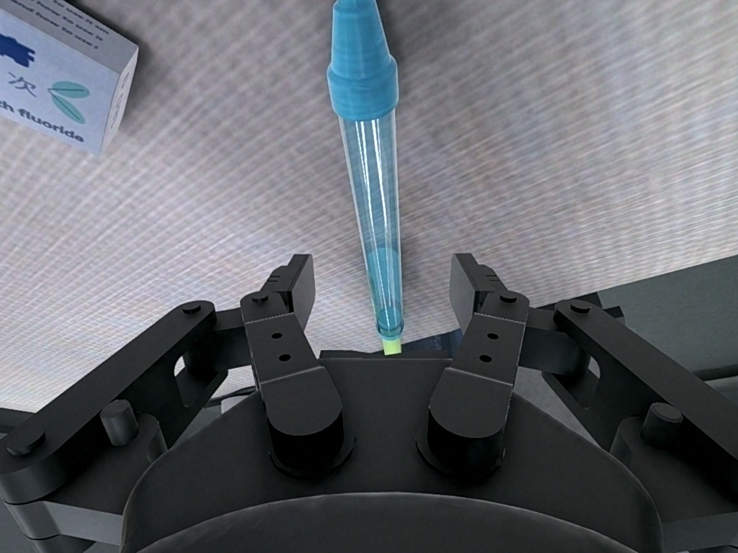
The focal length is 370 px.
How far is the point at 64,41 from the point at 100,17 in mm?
28

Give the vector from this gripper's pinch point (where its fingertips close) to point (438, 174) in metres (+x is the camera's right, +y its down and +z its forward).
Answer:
(0.038, -0.064, 0.078)

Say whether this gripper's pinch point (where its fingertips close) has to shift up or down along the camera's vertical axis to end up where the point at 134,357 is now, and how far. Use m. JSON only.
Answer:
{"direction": "down", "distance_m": 0.019}

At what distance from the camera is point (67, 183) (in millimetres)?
237

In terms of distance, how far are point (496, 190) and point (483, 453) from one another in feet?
0.709

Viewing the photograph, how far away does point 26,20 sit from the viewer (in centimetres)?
13.4

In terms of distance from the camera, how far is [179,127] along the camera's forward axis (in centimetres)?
20.3

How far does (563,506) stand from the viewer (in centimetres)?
5.4

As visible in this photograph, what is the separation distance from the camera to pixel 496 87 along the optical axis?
0.186m

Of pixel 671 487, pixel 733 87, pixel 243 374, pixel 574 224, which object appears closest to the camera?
pixel 671 487

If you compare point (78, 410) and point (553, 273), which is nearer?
point (78, 410)

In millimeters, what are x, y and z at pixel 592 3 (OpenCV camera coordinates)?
(93, -114, 156)

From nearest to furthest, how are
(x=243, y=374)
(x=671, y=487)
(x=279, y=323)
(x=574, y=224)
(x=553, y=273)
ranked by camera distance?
(x=671, y=487)
(x=279, y=323)
(x=574, y=224)
(x=553, y=273)
(x=243, y=374)

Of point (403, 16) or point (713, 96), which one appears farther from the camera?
point (713, 96)

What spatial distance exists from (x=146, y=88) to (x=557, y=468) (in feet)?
0.738

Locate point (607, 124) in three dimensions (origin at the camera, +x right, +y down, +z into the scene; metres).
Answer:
(0.130, -0.083, 0.204)

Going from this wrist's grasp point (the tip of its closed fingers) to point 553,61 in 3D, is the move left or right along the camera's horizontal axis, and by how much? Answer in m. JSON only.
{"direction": "right", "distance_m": 0.081}

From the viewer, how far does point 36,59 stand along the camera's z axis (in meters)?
0.141

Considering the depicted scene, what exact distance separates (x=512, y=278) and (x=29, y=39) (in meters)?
0.334

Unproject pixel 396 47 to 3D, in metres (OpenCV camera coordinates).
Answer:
(0.012, -0.104, 0.170)

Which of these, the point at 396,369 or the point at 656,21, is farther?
the point at 656,21

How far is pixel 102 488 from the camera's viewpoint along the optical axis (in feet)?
0.214

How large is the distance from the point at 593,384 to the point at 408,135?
0.156 meters

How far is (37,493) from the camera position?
63 millimetres

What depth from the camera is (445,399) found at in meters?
0.063

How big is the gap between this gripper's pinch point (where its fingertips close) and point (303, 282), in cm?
3.4
